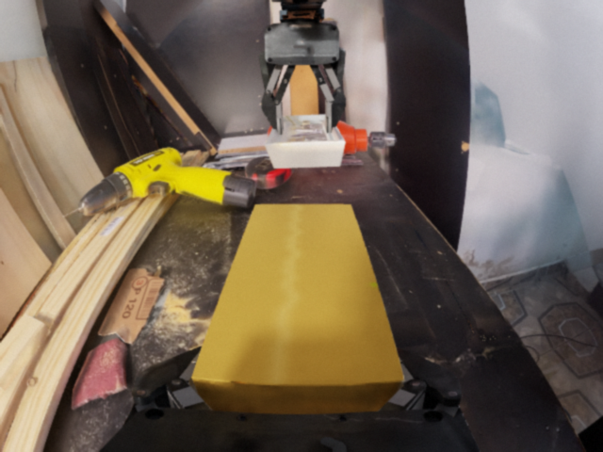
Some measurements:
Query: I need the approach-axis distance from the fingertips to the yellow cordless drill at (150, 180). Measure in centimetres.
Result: 19.9 cm more.
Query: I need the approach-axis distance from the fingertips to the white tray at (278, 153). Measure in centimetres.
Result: 13.1 cm more.
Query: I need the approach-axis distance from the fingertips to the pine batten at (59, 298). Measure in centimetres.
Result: 4.3 cm more.
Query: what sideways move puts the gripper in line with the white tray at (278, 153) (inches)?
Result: Around 0.8 in to the left.
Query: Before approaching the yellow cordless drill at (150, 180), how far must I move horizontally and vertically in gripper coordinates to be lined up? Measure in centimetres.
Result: The alignment correction needed for the yellow cordless drill at (150, 180) in the tool frame is 19.5 cm to the left and 13.7 cm up.
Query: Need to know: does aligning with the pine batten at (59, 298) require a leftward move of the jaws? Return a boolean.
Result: True
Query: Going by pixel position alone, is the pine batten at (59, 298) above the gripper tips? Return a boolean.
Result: True.
